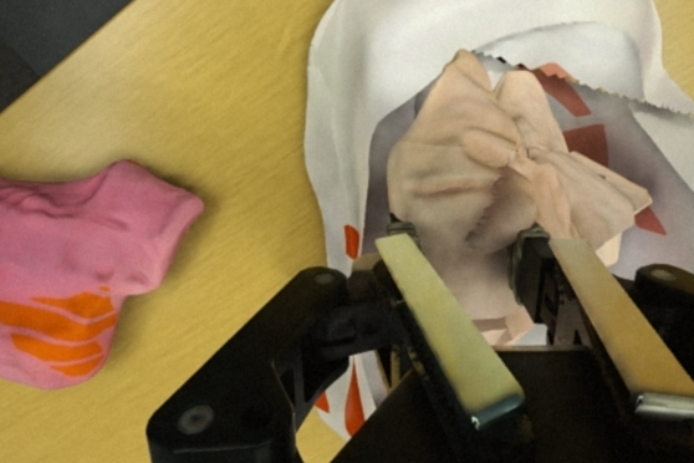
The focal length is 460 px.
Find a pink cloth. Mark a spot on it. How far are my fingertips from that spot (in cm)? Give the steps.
Where the fingertips would meet: at (453, 237), depth ≈ 17.0 cm
Pink cloth: at (25, 238), depth ≈ 30.6 cm
Forward = object depth − fingertip depth = 30.6 − 17.0 = 13.6 cm
Right of the fingertips ≈ -25.8 cm
Down from the fingertips ≈ 2.1 cm
Distance = √(forward² + right² + down²) = √(13.6² + (-25.8)² + 2.1²) = 29.2 cm
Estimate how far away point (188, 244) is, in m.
0.357
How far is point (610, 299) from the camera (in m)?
0.093
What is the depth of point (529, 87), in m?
0.236
